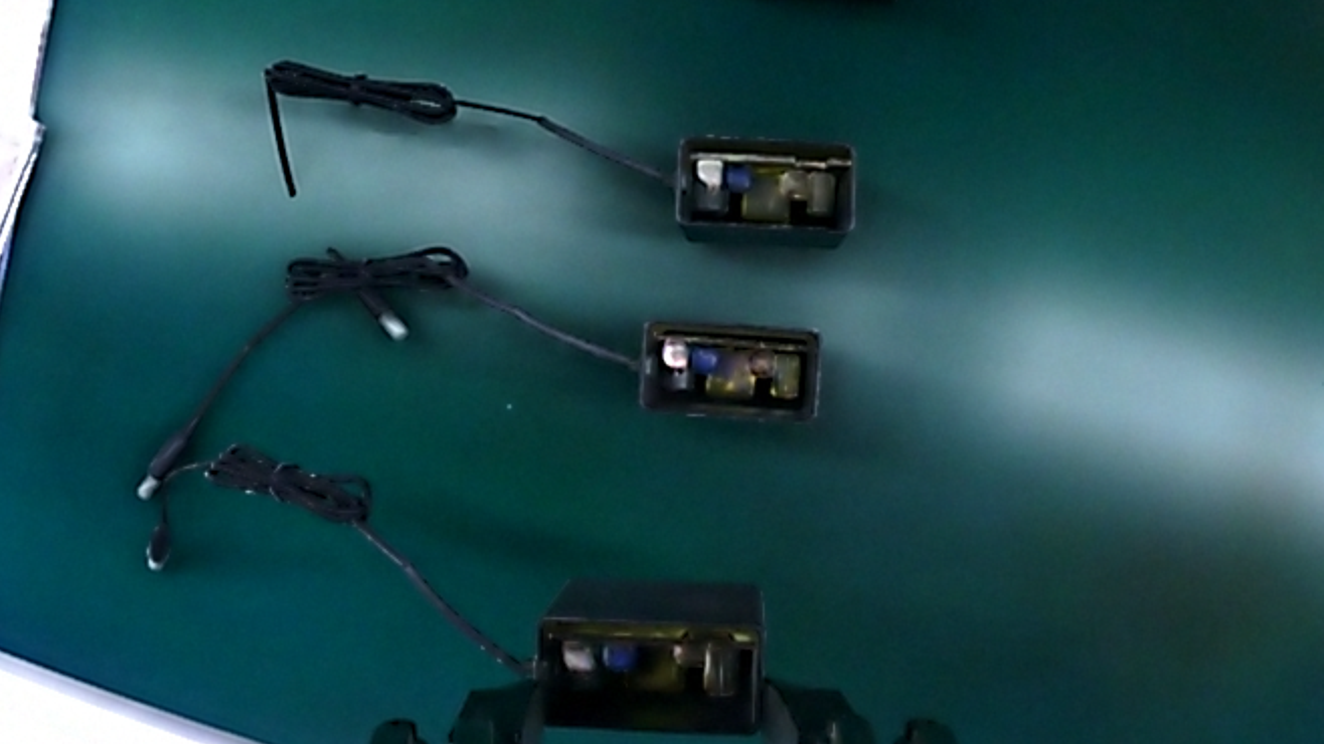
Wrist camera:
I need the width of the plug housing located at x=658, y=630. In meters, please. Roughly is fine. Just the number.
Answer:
0.05
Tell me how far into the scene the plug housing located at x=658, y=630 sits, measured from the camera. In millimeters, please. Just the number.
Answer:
227
